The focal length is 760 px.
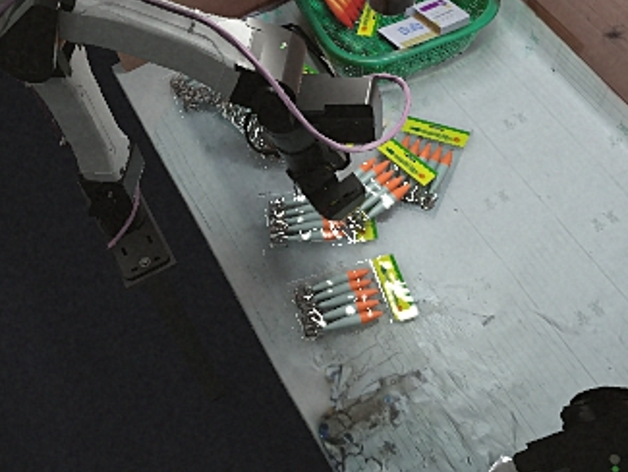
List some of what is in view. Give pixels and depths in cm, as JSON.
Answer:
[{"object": "bagged jig pack", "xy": [315, 298], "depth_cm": 101.5}]

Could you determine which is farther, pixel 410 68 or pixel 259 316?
pixel 410 68

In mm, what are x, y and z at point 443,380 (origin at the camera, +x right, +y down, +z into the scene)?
(161, 182, 969)

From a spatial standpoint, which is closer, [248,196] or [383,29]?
[248,196]

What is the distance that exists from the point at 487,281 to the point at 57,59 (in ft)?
2.01

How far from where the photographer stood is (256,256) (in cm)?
107.8

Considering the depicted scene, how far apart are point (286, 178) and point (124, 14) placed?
466mm

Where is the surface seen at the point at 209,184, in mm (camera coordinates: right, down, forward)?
(-159, -78, 1147)

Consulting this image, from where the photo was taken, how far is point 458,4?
4.189 feet

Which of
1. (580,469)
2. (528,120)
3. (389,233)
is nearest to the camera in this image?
(580,469)

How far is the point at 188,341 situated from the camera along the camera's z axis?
144.1cm

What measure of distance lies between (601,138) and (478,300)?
0.32 metres

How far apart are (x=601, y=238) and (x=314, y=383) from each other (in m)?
0.43

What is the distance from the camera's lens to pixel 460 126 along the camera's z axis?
46.09 inches

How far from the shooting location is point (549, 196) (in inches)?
43.24

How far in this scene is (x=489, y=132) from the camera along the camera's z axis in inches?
45.73

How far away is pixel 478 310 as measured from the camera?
3.331 feet

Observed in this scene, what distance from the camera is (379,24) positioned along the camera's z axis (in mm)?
1284
